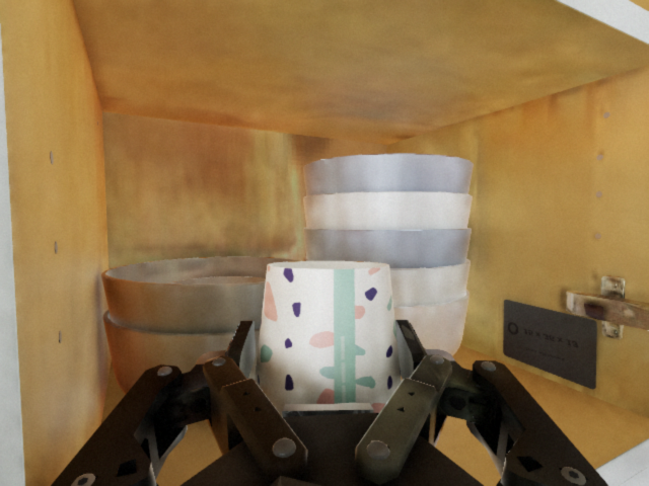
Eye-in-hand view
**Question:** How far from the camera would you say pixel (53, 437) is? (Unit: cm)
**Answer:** about 11.5 cm

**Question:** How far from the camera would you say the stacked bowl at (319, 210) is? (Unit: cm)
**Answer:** about 34.1 cm

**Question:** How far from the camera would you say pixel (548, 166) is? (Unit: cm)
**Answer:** about 32.5 cm

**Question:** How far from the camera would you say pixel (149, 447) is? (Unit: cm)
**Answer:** about 11.9 cm

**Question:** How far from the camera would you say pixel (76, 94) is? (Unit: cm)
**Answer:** about 19.1 cm

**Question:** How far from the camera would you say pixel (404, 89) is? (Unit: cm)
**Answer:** about 30.7 cm

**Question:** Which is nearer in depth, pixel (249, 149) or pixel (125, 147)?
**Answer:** pixel (125, 147)

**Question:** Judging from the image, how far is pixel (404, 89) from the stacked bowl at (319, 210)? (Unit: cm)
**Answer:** about 12.6 cm

